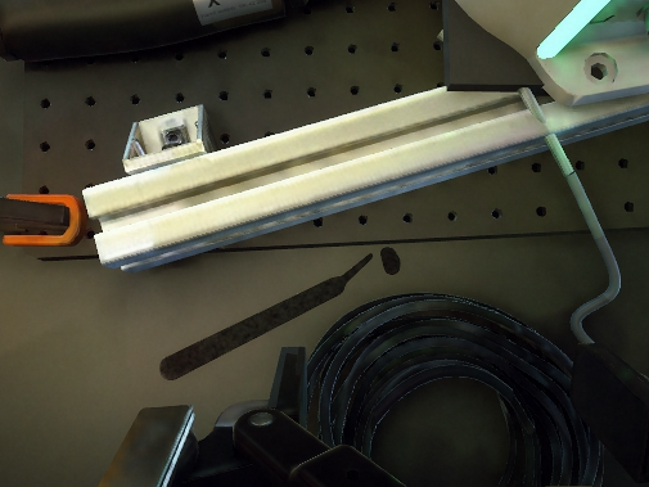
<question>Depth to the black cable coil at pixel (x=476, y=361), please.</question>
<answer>approximately 27.0 cm</answer>
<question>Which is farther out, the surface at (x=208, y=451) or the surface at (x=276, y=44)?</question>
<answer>the surface at (x=276, y=44)</answer>
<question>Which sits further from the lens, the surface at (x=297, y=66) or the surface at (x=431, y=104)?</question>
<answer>the surface at (x=297, y=66)</answer>
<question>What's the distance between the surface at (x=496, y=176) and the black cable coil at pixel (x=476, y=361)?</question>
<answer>approximately 10.5 cm</answer>
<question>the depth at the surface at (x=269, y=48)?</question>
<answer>approximately 30.8 cm</answer>
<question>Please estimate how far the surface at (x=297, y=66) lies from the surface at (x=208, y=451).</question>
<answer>approximately 24.6 cm</answer>
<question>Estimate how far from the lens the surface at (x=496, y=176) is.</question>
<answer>approximately 29.3 cm</answer>
